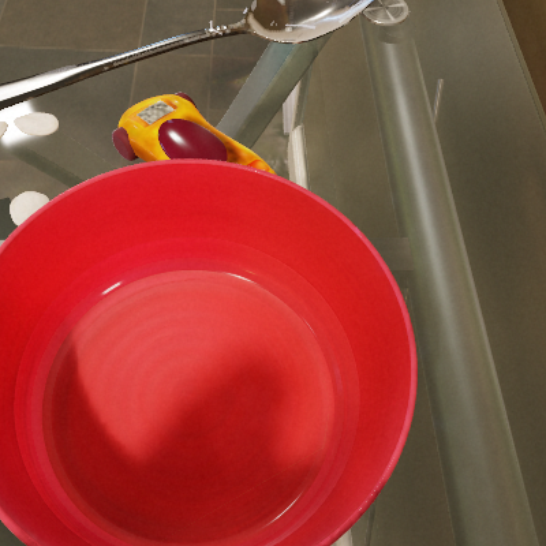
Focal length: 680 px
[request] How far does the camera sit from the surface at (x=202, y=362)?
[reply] roughly 22.3 centimetres
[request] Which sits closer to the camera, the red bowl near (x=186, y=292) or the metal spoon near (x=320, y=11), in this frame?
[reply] the red bowl
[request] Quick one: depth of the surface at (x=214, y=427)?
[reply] roughly 21.3 centimetres
